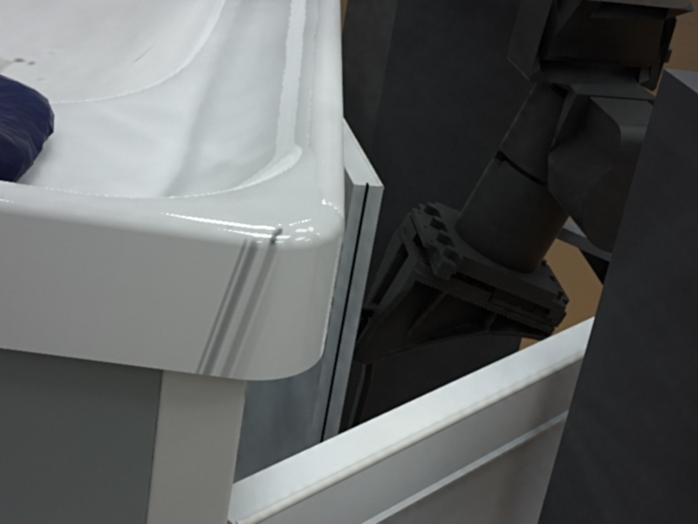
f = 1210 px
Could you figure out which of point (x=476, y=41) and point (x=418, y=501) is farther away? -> point (x=476, y=41)
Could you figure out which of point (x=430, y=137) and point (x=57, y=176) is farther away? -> point (x=430, y=137)
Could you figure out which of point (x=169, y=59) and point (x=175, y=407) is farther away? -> point (x=169, y=59)
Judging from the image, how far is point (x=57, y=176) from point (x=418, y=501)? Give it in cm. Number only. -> 21.0
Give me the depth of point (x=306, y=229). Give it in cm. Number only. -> 28.2
